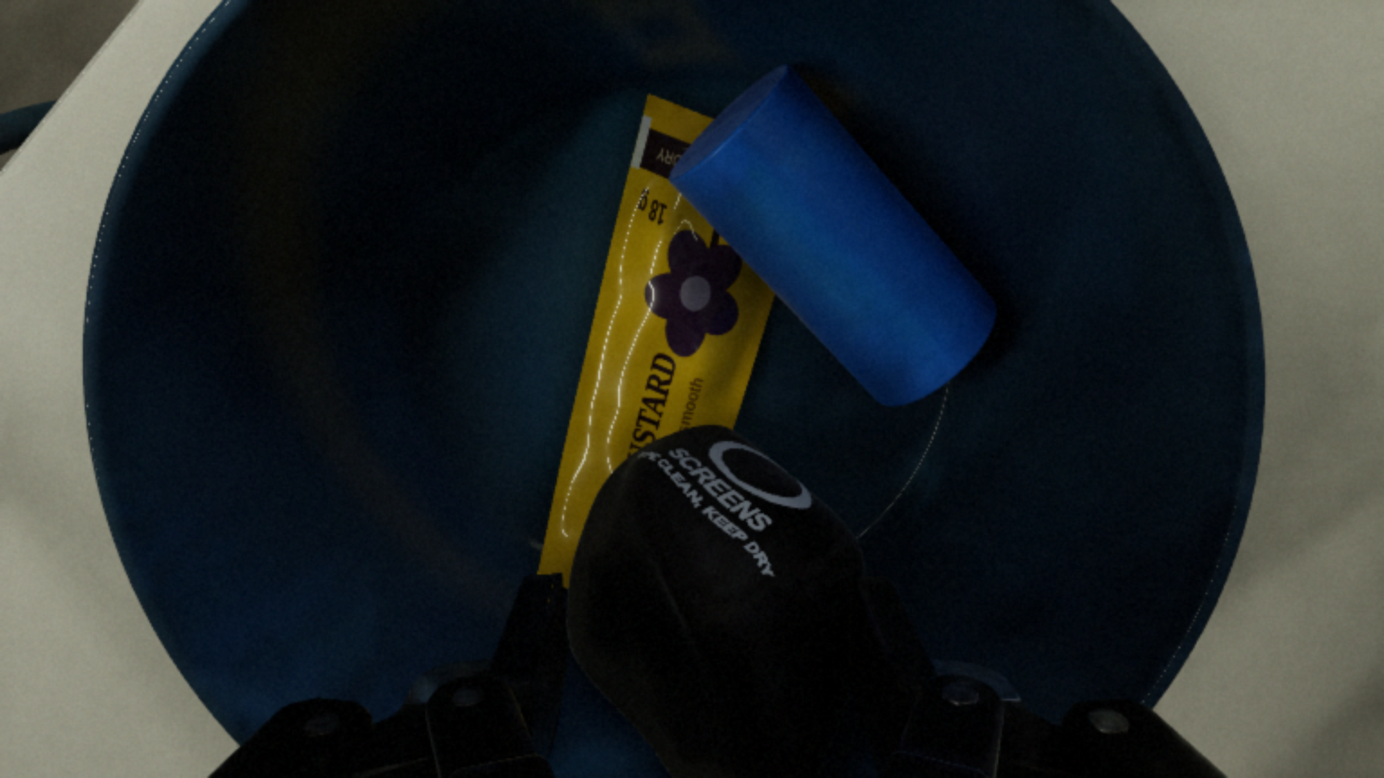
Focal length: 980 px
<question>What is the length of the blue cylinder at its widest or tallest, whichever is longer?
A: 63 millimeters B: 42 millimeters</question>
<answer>A</answer>
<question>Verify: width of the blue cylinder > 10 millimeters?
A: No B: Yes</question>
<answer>B</answer>
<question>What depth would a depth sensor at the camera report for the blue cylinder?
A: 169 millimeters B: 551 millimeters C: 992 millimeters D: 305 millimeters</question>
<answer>A</answer>
